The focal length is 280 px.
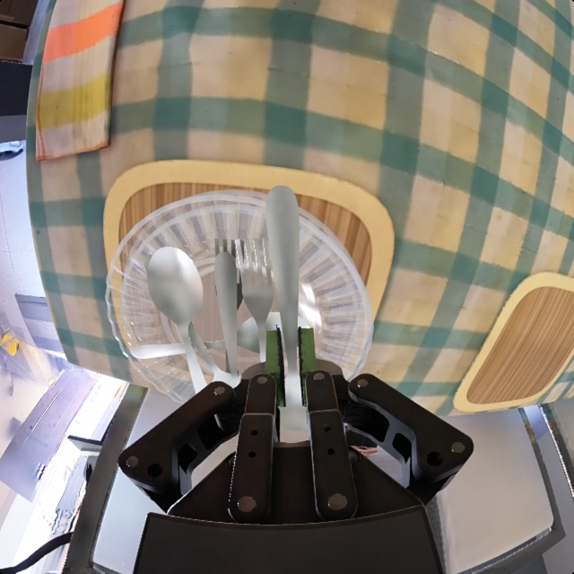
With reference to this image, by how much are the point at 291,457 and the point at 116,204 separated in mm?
249

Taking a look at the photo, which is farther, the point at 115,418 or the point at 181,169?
the point at 115,418

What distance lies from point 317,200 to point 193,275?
0.113 m

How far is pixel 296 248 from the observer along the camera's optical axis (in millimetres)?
133

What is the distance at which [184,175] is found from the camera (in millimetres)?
208

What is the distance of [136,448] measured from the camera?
8.1 cm

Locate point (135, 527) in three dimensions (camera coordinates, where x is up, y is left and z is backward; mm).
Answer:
(-270, 169, -196)

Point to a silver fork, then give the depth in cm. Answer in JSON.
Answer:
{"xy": [252, 293], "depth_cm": 19.1}

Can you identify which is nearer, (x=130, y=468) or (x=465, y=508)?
(x=130, y=468)

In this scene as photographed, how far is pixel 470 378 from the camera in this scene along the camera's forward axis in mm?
311

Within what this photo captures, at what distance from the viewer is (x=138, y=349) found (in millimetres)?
230

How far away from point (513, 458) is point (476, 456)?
3.79 inches

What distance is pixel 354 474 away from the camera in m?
0.074

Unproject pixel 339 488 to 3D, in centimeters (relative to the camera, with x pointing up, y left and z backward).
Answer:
(-5.8, -1.5, -6.5)

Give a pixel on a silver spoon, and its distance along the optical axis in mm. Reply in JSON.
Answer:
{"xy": [175, 291], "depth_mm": 182}

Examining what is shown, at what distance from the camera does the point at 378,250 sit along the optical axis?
235mm

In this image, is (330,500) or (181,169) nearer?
(330,500)

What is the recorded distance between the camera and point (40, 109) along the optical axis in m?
0.159

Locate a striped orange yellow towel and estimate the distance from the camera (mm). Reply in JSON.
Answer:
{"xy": [74, 75], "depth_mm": 149}

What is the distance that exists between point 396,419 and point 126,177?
26.2 centimetres
